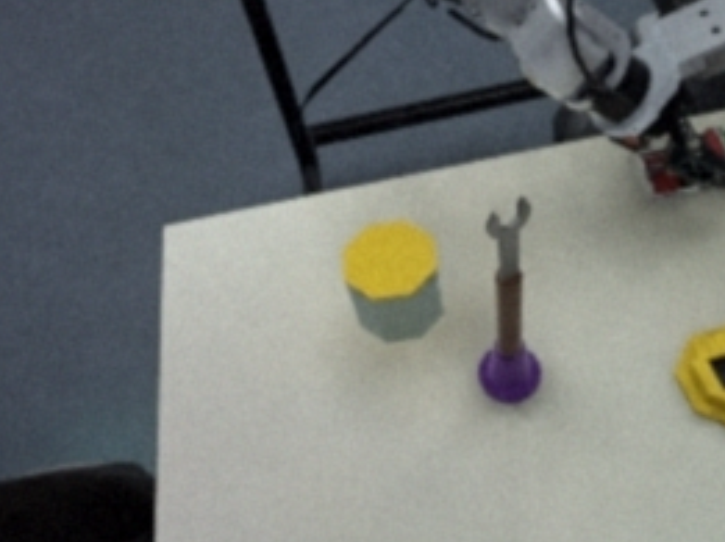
**Work out how far the spanner at pixel (x=512, y=301) is from the camera's viewpoint. Roughly is fine.**
roughly 41 cm

**From this vantage point, how far off is the octagonal transparent container at pixel (x=401, y=268)? Roughly is fine.**
roughly 50 cm

**Out of the spot at (x=231, y=418) and the spot at (x=501, y=343), which one is the farther away?**
the spot at (x=231, y=418)

**depth from camera for the spot at (x=229, y=90)
Roughly is fine.**
roughly 213 cm

**Need depth of the spot at (x=398, y=421) from the camera. Roughly is fine.**
roughly 50 cm

**Pick the farther one: the spot at (x=259, y=462) or the spot at (x=120, y=265).**
the spot at (x=120, y=265)

**I'm checking: the spot at (x=681, y=43) further than 100 cm from the camera? Reply YES or NO.**
NO

